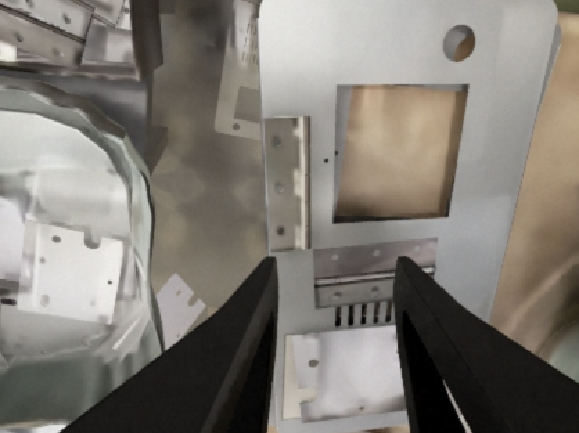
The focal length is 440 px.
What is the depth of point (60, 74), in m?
0.279
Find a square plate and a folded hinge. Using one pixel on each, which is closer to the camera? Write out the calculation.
Square plate: at (362, 361), depth: about 27.6 cm
Folded hinge: at (294, 154), depth: about 21.1 cm
Depths: 21.1 < 27.6
Answer: folded hinge
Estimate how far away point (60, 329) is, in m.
0.374
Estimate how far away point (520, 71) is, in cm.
21.4
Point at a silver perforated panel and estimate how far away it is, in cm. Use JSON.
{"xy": [412, 32], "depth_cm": 19.8}
